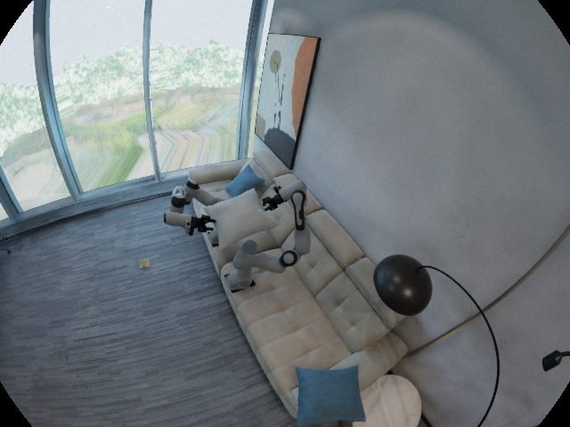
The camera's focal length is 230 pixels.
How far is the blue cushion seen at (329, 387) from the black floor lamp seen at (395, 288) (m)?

0.73 m

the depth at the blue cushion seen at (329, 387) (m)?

1.06 m

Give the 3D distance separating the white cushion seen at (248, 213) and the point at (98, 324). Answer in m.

1.91 m

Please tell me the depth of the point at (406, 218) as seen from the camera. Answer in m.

1.35 m

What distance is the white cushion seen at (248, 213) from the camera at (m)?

1.46 m

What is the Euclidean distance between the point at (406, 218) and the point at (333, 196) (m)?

0.74 m

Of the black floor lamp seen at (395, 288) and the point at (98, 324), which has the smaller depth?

The black floor lamp seen at (395, 288)

